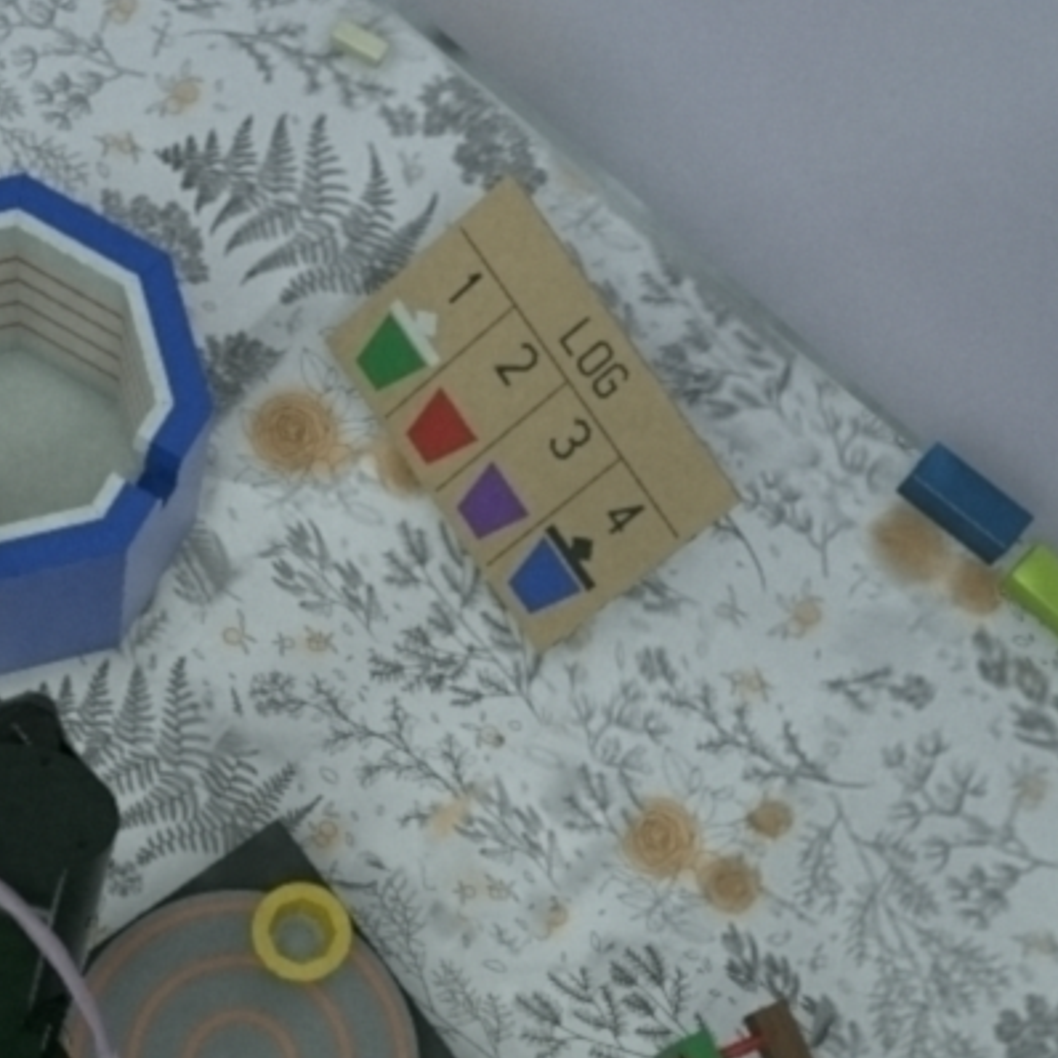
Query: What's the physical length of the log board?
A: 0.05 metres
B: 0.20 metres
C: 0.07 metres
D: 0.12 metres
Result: B
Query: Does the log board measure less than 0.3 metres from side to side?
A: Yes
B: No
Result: A
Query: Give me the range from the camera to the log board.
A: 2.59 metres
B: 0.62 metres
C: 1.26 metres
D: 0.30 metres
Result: C
